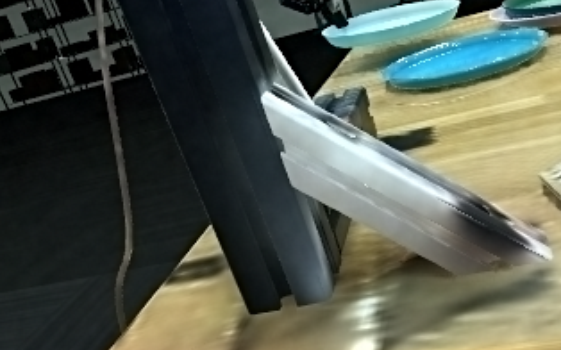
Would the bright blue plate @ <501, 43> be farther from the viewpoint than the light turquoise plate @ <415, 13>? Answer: nope
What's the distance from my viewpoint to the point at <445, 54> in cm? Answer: 77.2
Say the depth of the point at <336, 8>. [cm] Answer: 94.2
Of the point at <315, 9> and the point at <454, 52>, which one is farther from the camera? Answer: point at <315, 9>
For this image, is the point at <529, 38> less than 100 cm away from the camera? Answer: yep
